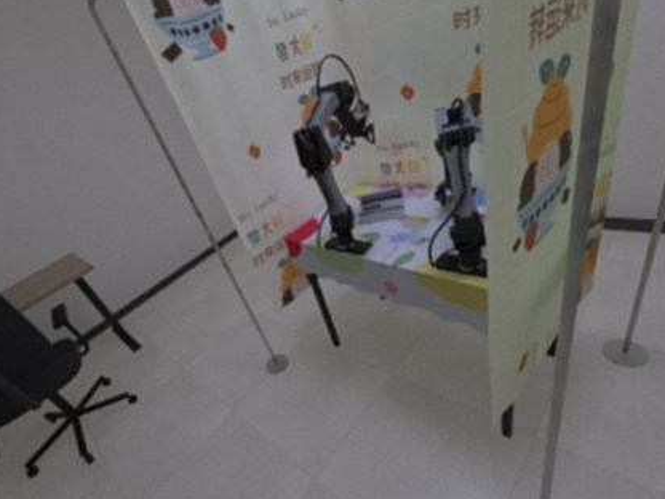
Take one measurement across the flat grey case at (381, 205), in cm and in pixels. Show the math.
Real size ≈ 18.7 cm
Opposite edges: (359, 210), (402, 202)
Size in pixels = √((402 − 359)² + (210 − 202)²) = 44 px
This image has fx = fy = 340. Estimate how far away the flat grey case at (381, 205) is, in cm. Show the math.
Distance from the camera = focal length × real size ÷ size in pixels = 340 × 18.7 ÷ 44 = 144.5 cm
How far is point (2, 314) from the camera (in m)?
1.474
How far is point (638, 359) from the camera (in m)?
1.366
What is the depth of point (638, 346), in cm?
140.6
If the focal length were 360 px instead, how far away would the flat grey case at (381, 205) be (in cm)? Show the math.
Distance from the camera = focal length × real size ÷ size in pixels = 360 × 18.7 ÷ 44 = 153.0 cm
